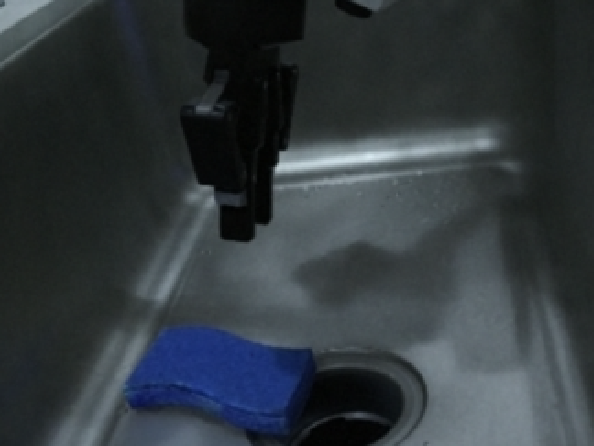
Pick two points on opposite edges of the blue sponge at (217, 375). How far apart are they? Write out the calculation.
True size ≈ 11.8 cm
Opposite edges: (139, 361), (309, 393)
Apparent size = √((309 - 139)² + (393 - 361)²) = 173 px
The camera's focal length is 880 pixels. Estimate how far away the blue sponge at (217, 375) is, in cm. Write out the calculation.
Depth = focal length · true size / apparent size = 880 · 11.8 / 173 = 60.0 cm
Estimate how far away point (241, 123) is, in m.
0.523
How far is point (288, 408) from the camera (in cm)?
55.4
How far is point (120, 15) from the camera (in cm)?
81.3
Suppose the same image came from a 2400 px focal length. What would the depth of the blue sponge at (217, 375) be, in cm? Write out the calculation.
Depth = focal length · true size / apparent size = 2400 · 11.8 / 173 = 163.7 cm
